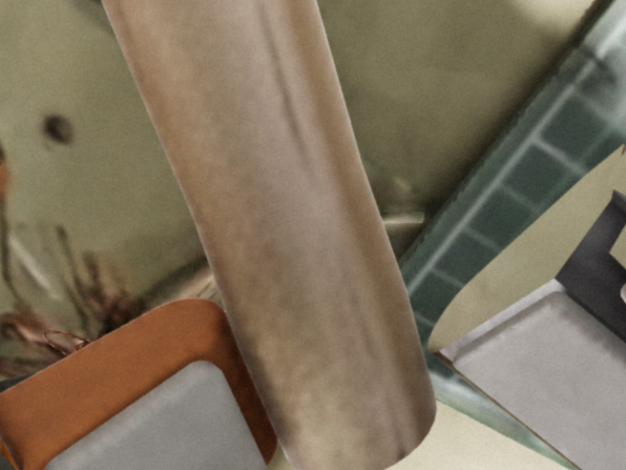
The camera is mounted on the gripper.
The distance between the lens and the spot at column 101, row 27 is 0.137 m.
The spot at column 232, row 282 and the spot at column 420, row 250 sit about 0.080 m from each other.
The actual distance between the spot at column 377, row 191 and the spot at column 491, row 136 is close to 0.028 m.
The estimated depth of the spot at column 543, row 98 from the camera is 0.142 m.
